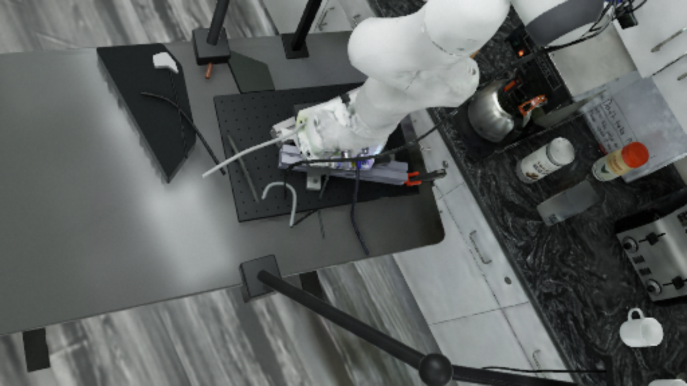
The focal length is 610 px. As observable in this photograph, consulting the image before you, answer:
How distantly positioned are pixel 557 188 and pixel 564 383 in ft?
3.083

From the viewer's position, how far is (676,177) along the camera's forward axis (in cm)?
188.7

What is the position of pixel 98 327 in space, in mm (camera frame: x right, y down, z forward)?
(-879, 484, 2188)

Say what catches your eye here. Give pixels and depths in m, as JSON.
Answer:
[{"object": "bottle", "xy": [612, 161], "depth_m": 1.836}, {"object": "white mug", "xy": [652, 333], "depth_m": 1.749}]

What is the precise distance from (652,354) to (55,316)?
1608mm

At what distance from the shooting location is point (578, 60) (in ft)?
4.742

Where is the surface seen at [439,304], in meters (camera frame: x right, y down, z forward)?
(0.360, 0.420, 2.286)

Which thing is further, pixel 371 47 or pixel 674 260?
pixel 674 260

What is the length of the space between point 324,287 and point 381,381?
17.16 inches

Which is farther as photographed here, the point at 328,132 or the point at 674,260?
the point at 674,260

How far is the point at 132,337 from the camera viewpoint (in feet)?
7.255

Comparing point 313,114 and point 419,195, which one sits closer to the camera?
point 313,114

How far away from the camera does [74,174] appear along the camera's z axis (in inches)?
51.20

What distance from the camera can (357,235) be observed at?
1.436 m

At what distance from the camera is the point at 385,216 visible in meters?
1.479

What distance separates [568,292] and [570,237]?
0.554 ft

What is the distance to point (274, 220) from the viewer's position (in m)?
1.396

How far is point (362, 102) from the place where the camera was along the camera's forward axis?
49.59 inches
